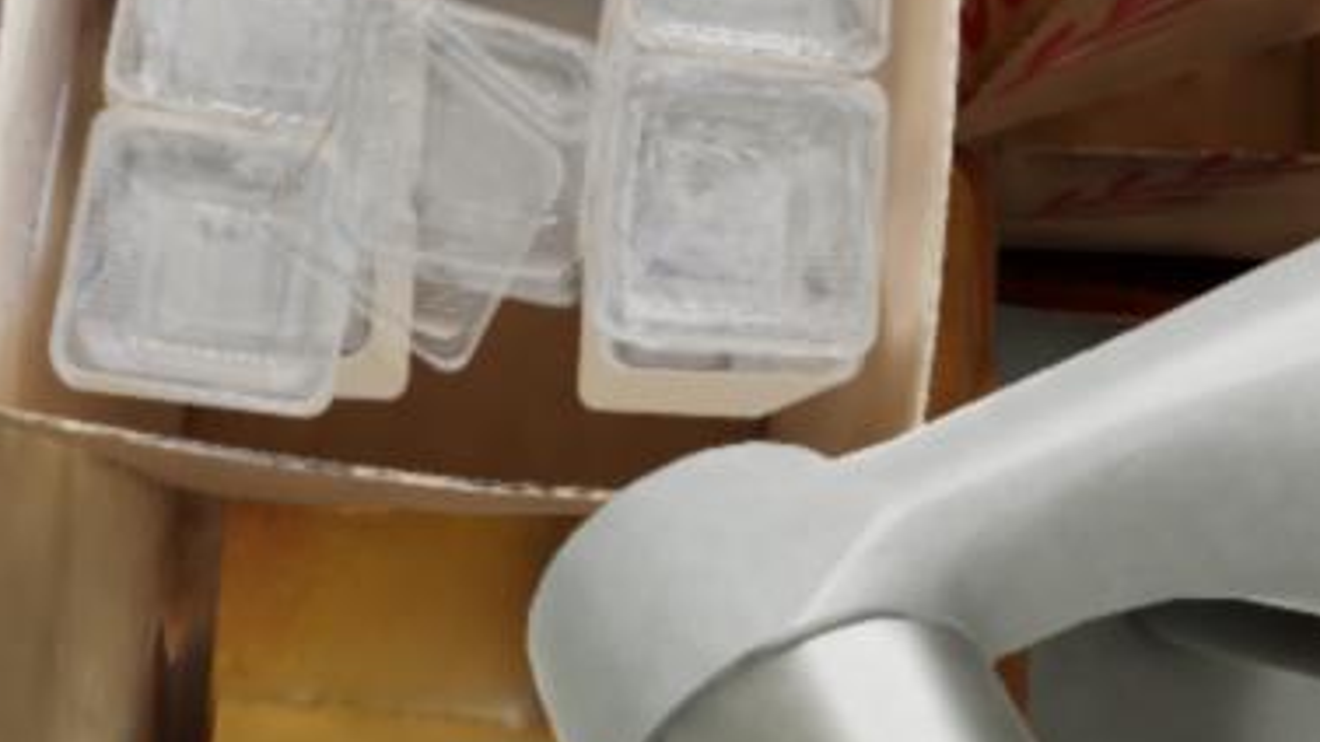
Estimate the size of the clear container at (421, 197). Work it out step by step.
Actual size ≈ 9.6 cm
Edge pixels: (448, 286), (491, 11)
Size in pixels = √((491 − 448)² + (286 − 11)²) = 278 px
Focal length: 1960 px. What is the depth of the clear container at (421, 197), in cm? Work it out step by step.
Depth = focal length × actual size / size in pixels = 1960 × 9.6 / 278 = 67.7 cm
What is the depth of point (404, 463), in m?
1.017
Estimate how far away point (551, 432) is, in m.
1.023
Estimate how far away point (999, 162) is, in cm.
109.0
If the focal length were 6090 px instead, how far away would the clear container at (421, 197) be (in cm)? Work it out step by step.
Depth = focal length × actual size / size in pixels = 6090 × 9.6 / 278 = 210.3 cm
